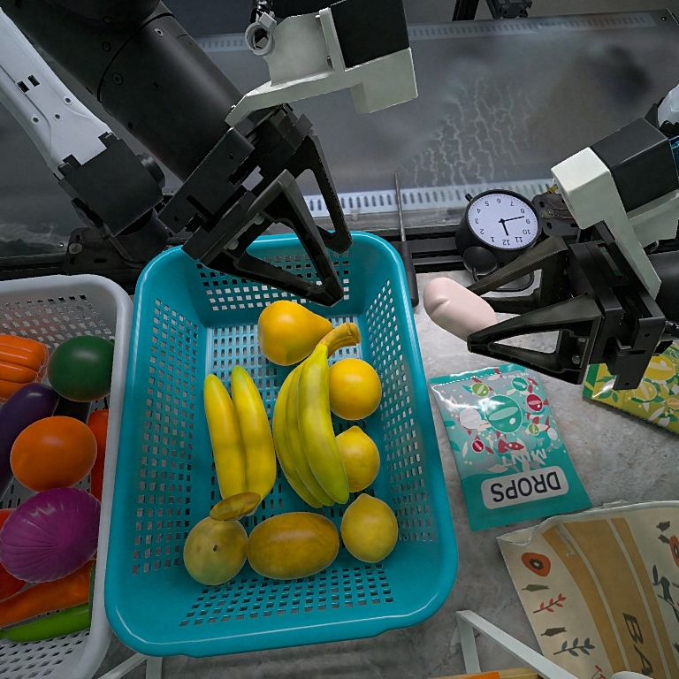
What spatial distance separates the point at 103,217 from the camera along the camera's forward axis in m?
0.40

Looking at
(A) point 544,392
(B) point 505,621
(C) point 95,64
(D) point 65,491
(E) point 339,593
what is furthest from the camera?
(A) point 544,392

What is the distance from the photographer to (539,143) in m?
0.64

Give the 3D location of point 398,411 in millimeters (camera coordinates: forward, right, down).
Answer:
(404, 57, 70)

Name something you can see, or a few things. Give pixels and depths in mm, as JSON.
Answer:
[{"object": "black alarm clock", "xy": [511, 218], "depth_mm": 520}, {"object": "white basket", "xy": [35, 289], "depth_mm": 412}, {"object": "yellow brown oval fruit", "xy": [315, 537], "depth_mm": 368}, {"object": "pink soap", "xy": [443, 304], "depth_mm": 273}, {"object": "yellow lemon", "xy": [362, 517], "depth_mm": 375}, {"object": "teal basket", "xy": [165, 603], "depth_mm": 339}]

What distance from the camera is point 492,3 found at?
0.77 meters

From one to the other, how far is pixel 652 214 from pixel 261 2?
0.22 metres

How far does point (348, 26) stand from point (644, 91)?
2.467ft

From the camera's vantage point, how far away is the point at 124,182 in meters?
0.41

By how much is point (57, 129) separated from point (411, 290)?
1.266 ft

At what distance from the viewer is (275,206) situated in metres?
0.21

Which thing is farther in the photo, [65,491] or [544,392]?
[544,392]

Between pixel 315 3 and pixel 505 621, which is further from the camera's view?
pixel 315 3

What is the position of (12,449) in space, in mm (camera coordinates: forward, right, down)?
(369, -289, 97)

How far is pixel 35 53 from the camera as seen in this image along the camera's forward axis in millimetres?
353

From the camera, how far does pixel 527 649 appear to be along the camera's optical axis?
0.877 feet

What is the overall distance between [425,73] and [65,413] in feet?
2.38

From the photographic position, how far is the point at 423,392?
1.204 ft
